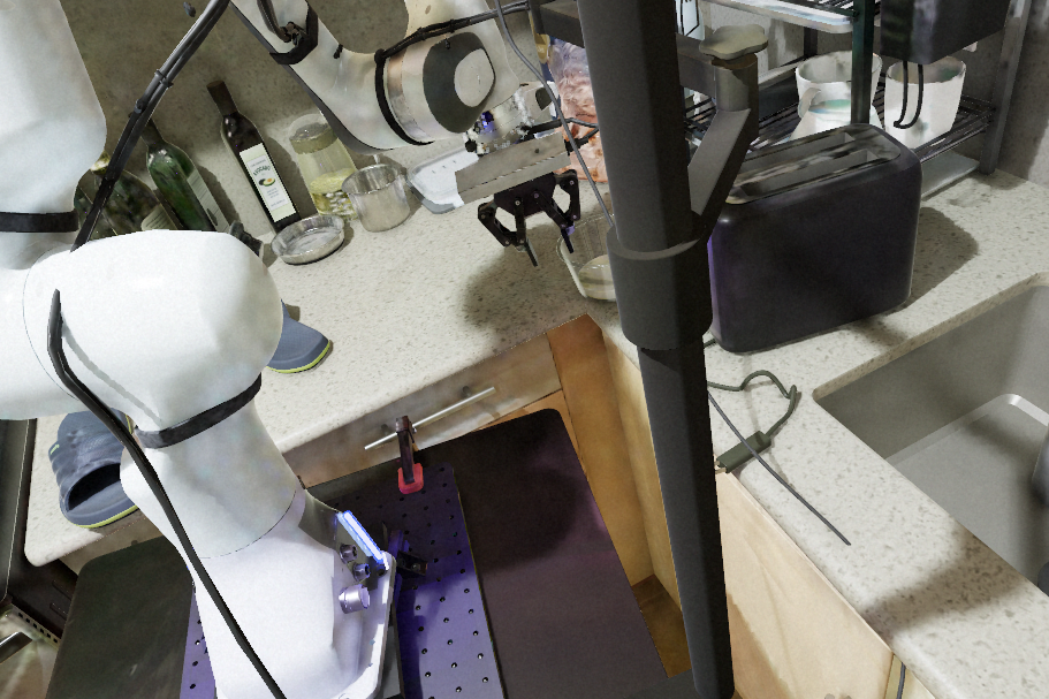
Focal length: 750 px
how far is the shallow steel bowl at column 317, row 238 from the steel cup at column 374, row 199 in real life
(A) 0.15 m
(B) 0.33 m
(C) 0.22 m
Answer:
A
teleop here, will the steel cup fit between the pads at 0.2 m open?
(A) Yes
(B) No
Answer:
A
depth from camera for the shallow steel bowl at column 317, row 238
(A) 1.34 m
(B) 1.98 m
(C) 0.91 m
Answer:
A
